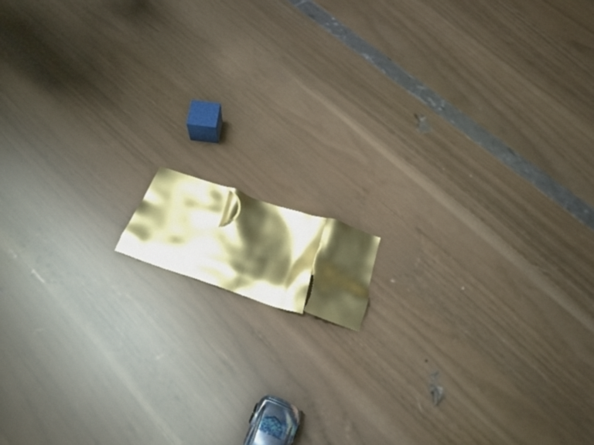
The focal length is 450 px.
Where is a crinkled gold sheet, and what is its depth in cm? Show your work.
Location: (208, 207)
Opposite edges: (200, 218), (234, 195)
Span in pixels = √((234 − 200)² + (218 − 195)²) = 41 px
True span ≈ 3.4 cm
Distance = focal length × true span / span in pixels = 450 × 3.4 / 41 = 37.3 cm
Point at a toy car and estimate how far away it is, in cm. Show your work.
Location: (274, 412)
Opposite edges: (250, 417), (297, 431)
Span in pixels = √((297 − 250)² + (431 − 417)²) = 49 px
True span ≈ 3.3 cm
Distance = focal length × true span / span in pixels = 450 × 3.3 / 49 = 30.3 cm
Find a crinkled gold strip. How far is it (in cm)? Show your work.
Location: (241, 259)
Opposite edges: (135, 210), (369, 282)
Span in pixels = √((369 − 135)² + (282 − 210)²) = 245 px
True span ≈ 19.6 cm
Distance = focal length × true span / span in pixels = 450 × 19.6 / 245 = 36.0 cm
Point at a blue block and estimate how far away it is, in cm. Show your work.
Location: (199, 113)
Opposite edges: (202, 141), (206, 102)
Span in pixels = √((206 − 202)² + (141 − 102)²) = 39 px
True span ≈ 3.4 cm
Distance = focal length × true span / span in pixels = 450 × 3.4 / 39 = 39.2 cm
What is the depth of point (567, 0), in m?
0.509
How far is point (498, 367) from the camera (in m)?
0.343
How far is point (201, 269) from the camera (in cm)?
34.7
